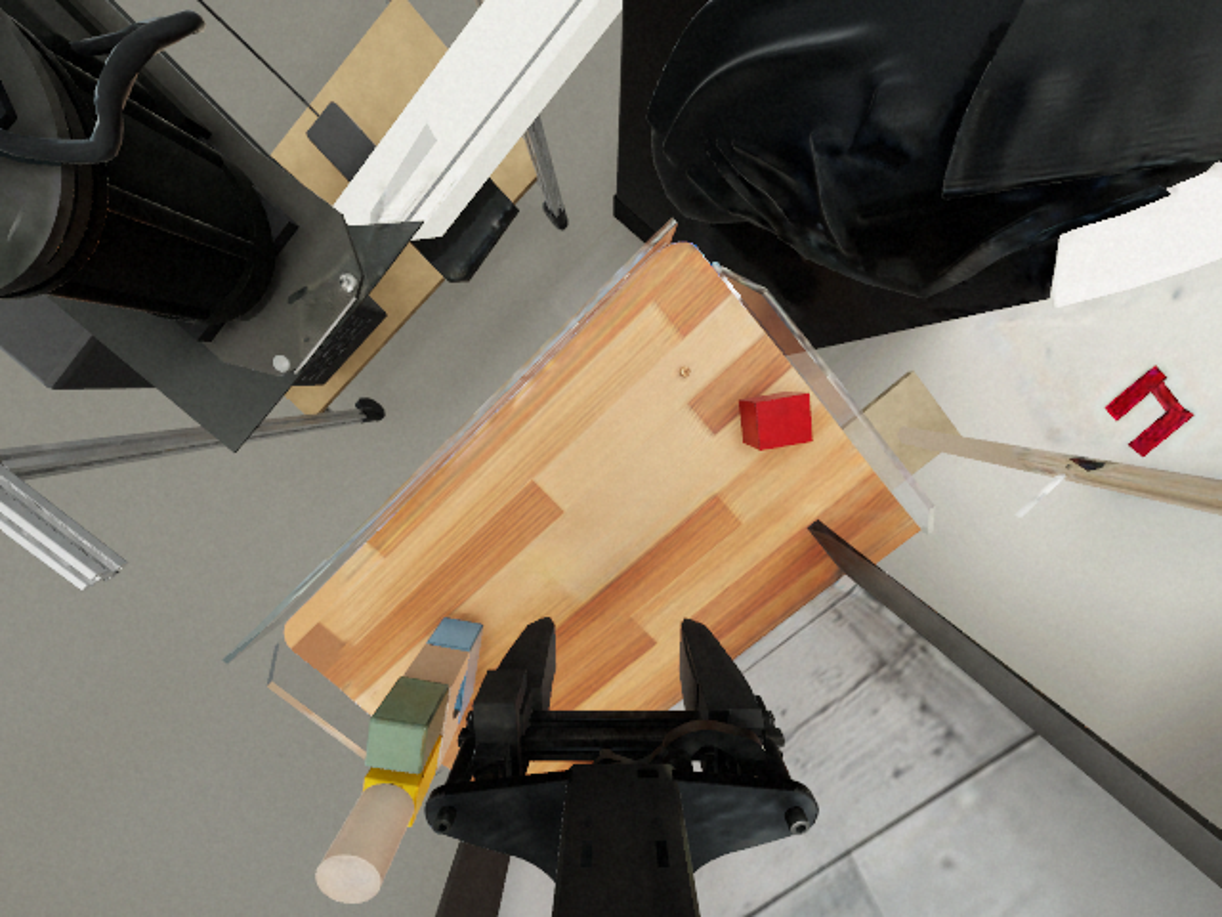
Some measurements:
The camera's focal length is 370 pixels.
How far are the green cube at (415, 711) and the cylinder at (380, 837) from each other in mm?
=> Approximately 49 millimetres
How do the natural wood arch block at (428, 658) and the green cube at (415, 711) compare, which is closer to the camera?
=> The green cube
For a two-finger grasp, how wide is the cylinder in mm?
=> Approximately 27 millimetres
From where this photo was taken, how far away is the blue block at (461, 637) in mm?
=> Approximately 254 millimetres
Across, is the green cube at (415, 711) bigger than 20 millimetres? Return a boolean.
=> True
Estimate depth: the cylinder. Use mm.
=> Approximately 172 millimetres
